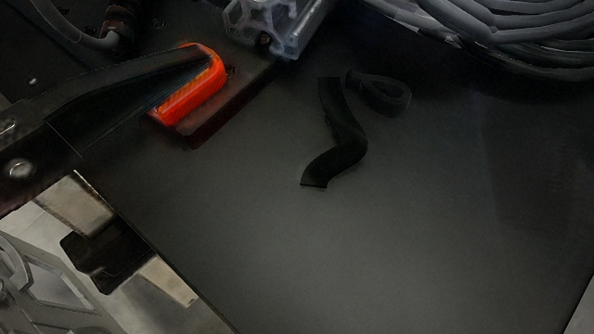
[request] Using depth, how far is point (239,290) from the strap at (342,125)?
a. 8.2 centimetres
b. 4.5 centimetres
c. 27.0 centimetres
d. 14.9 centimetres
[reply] a
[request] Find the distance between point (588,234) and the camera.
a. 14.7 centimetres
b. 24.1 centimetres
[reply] a
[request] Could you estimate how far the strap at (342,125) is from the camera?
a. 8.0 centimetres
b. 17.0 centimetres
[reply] b
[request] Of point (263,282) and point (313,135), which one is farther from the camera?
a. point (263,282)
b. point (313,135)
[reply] b
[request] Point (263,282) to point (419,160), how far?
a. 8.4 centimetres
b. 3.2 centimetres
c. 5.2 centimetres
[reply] a
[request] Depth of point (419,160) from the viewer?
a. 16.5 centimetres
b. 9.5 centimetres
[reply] a
